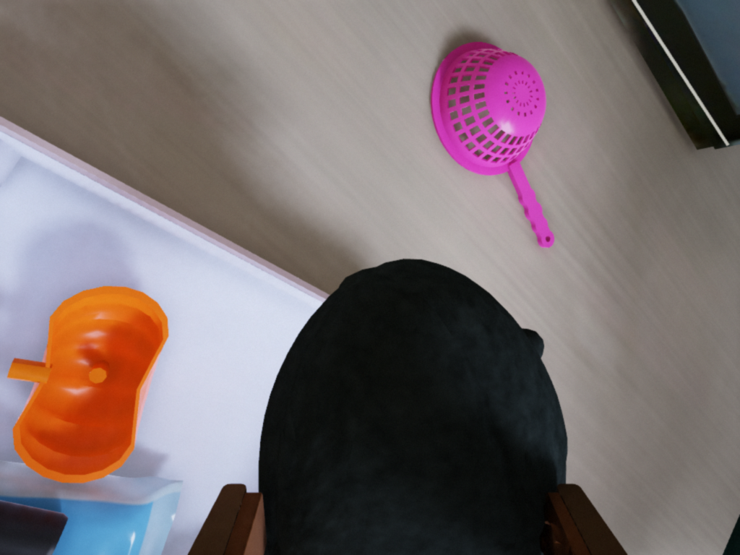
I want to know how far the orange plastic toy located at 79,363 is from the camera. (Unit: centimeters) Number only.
18.3
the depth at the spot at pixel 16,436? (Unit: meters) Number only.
0.154
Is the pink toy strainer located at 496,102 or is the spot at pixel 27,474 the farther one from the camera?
pink toy strainer located at 496,102
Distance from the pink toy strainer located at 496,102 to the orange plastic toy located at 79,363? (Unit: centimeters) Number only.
22.6
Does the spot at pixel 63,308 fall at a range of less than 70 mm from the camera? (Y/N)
N
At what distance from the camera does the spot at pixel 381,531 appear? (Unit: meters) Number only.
0.075
